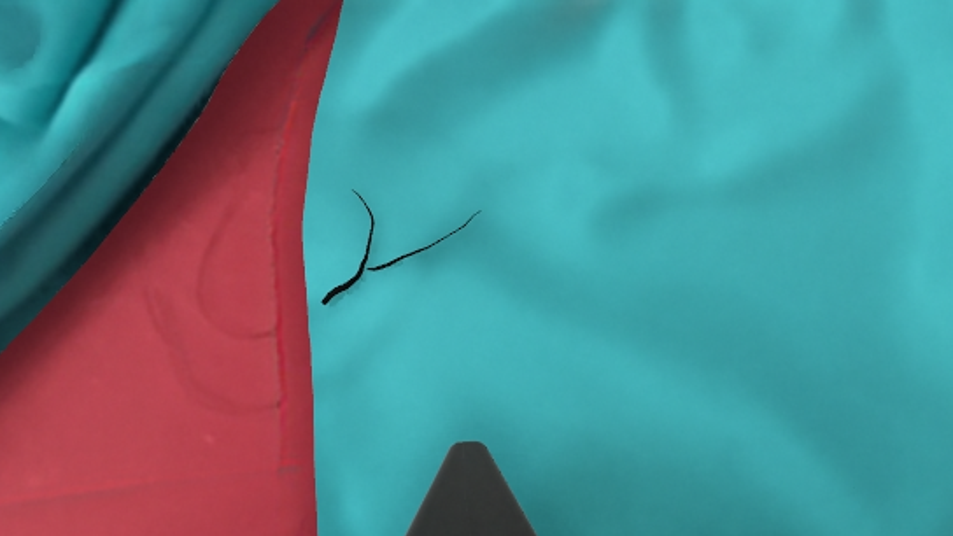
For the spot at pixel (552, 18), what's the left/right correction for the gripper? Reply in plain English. It comes to 0.7 inches to the right.
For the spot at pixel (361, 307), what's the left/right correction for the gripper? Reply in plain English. It comes to 0.8 inches to the left.
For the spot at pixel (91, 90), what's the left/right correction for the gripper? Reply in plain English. It comes to 2.8 inches to the left.
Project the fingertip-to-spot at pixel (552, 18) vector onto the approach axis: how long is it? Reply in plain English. Roughly 3.5 inches ahead of the tips.
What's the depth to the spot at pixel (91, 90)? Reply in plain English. Maybe 5.1 inches.
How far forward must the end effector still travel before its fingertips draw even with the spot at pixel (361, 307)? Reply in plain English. Something like 1.4 inches.
